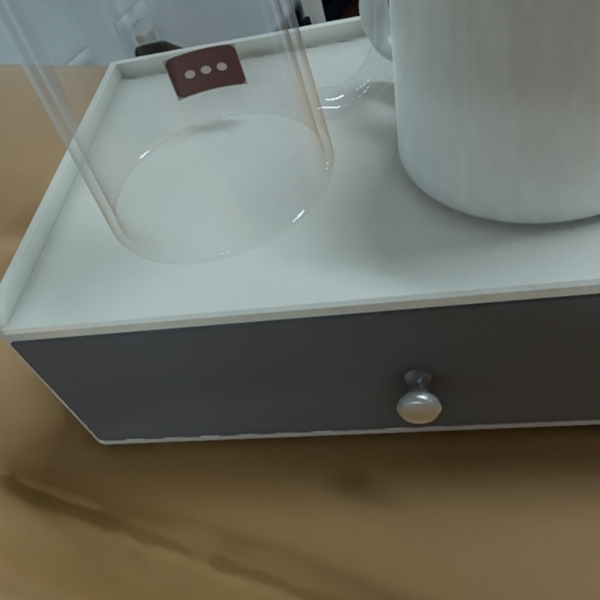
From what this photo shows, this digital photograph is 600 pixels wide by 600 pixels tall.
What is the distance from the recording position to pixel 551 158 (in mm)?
153

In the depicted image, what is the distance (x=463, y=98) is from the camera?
0.151 metres

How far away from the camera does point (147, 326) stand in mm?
182

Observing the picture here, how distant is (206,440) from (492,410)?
9.9 centimetres

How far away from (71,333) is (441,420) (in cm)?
11.5

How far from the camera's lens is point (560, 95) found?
0.464ft

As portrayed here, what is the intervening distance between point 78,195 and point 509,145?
14.5 cm

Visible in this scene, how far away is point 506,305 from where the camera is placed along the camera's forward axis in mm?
163

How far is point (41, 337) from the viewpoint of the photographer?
19.0 cm

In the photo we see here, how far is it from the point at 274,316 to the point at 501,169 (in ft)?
0.223

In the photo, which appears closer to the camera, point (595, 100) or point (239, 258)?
point (595, 100)

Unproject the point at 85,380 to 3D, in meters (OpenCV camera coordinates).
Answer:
(-0.067, 0.025, 0.205)

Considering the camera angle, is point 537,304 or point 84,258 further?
point 84,258

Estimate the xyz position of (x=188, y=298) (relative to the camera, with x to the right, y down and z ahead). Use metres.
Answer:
(-0.031, -0.001, 0.182)

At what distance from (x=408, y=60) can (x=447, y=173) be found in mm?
30

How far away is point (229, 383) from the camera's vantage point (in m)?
0.200

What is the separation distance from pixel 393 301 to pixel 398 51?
0.063m

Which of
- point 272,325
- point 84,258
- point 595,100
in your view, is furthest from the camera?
point 84,258

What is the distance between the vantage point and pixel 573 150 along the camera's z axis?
0.151m

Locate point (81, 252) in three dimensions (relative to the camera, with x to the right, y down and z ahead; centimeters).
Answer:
(-6.8, -1.5, 20.6)

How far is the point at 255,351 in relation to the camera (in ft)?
0.611

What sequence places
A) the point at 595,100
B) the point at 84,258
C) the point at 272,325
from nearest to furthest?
the point at 595,100
the point at 272,325
the point at 84,258

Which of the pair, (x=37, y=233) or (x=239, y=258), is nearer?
(x=239, y=258)
